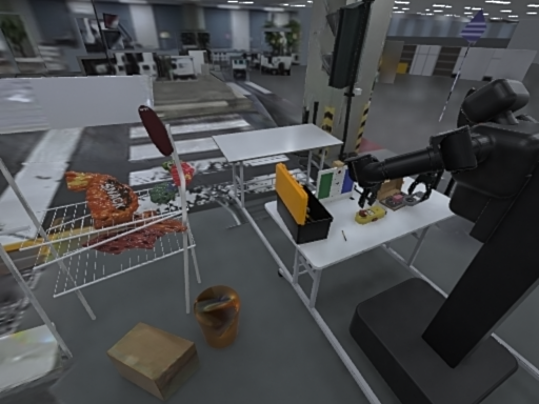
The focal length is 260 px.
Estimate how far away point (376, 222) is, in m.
1.510
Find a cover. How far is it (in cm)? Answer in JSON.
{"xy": [378, 208], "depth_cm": 154.9}
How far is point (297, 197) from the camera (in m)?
1.189
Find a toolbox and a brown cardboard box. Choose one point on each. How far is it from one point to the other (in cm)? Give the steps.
Toolbox: pixel (292, 205), depth: about 127.1 cm
Brown cardboard box: pixel (161, 370), depth: about 125.6 cm
Difference in the image plane: about 103.3 cm
Depth difference = 127.1 - 125.6 = 1.5 cm
Distance = sqrt(difference in the image plane^2 + depth difference^2) = sqrt(103.3^2 + 1.5^2) = 103.3 cm
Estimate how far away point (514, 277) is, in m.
0.918
